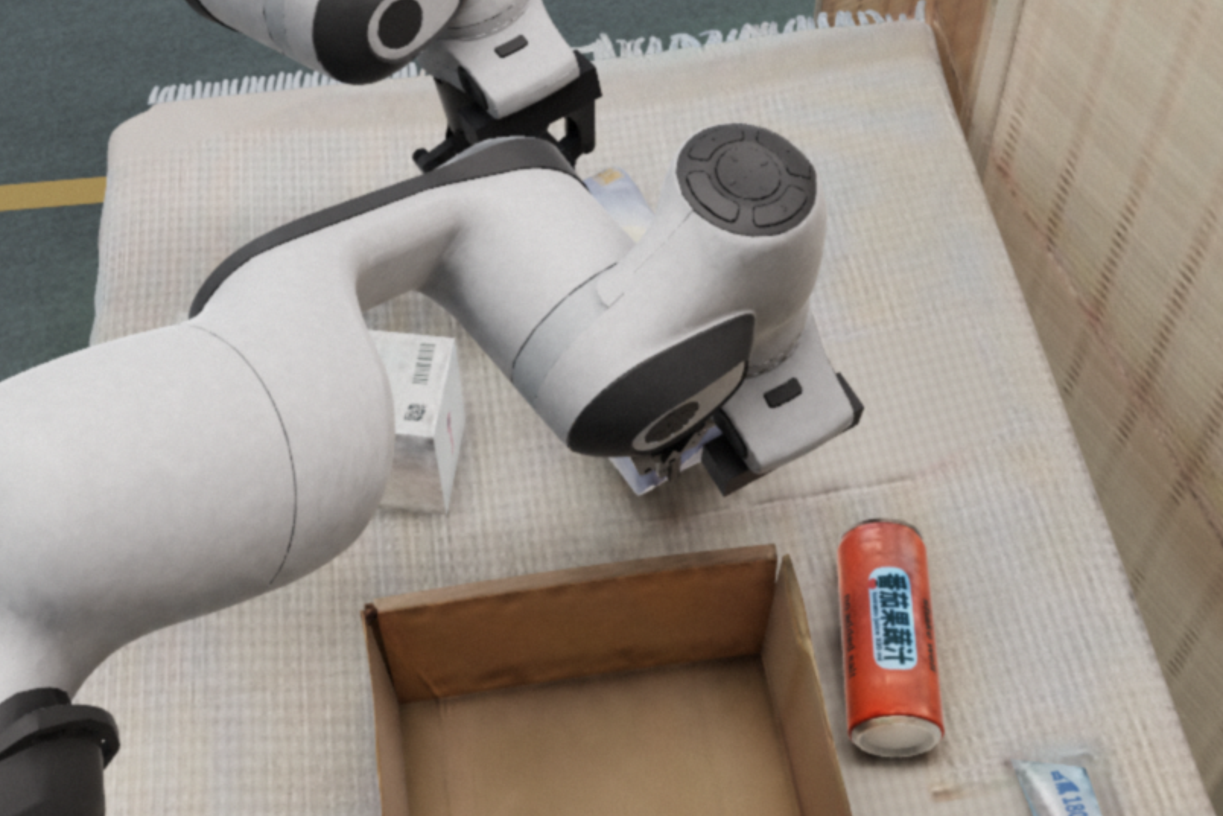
What's the actual width across the red can in mm? Reply in plain English.

Looks like 58 mm.

What length does the red can have in mm? Reply in plain English.

Approximately 151 mm.

